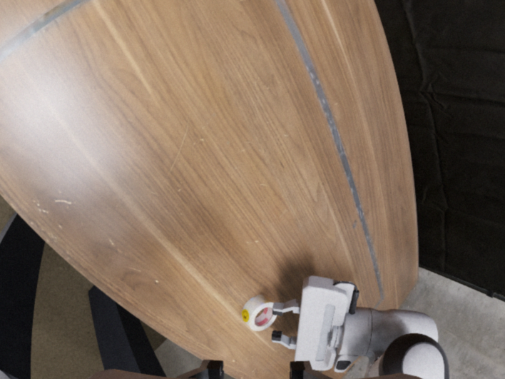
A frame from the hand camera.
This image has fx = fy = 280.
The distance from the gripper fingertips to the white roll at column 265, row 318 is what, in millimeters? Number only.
346
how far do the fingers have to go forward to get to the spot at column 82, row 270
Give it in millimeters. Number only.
116
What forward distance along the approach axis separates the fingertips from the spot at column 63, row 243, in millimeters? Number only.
92
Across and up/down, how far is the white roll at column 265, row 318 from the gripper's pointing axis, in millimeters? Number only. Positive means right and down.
[3, 72]
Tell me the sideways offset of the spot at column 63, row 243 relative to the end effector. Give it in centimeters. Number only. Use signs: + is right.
-24
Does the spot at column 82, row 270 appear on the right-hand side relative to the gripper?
Nope
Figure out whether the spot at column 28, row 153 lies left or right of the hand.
left
